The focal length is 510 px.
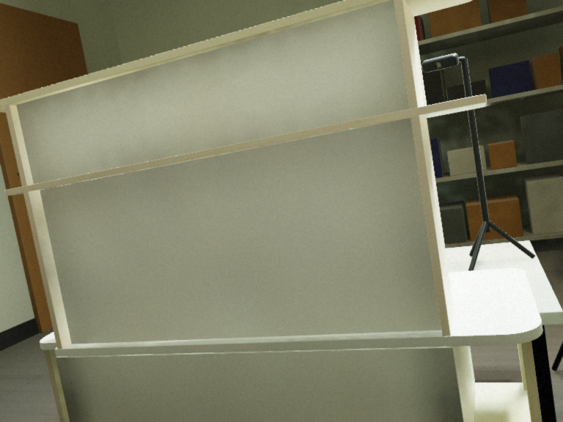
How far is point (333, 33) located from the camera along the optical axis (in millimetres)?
603

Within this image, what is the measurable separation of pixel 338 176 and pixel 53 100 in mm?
448

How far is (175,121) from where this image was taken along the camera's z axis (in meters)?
0.696

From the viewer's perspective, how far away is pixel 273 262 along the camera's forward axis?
26.79 inches

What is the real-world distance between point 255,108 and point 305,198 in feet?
0.428

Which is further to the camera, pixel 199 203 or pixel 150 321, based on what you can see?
pixel 150 321

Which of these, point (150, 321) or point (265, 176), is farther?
point (150, 321)

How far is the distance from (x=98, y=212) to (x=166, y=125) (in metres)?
0.183

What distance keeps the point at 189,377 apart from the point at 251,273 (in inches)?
7.07

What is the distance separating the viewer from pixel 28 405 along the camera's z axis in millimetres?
2064

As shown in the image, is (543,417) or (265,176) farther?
(543,417)

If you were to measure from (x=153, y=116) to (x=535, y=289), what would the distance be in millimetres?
841

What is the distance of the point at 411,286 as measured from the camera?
62.0cm

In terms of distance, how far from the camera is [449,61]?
1.224m

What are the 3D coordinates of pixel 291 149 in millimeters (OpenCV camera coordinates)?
(13, -77, 647)

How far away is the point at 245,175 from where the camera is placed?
675mm

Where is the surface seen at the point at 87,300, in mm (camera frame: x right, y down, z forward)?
(-306, 140, 807)

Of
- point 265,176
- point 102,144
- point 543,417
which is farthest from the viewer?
point 543,417

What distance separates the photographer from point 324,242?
2.133 feet

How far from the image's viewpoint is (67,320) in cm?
82.8

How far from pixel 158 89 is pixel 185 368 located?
393mm

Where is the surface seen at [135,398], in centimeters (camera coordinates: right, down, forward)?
(-21.9, 28.2, 76.9)

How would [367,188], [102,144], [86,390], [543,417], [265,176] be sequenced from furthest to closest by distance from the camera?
1. [543,417]
2. [86,390]
3. [102,144]
4. [265,176]
5. [367,188]
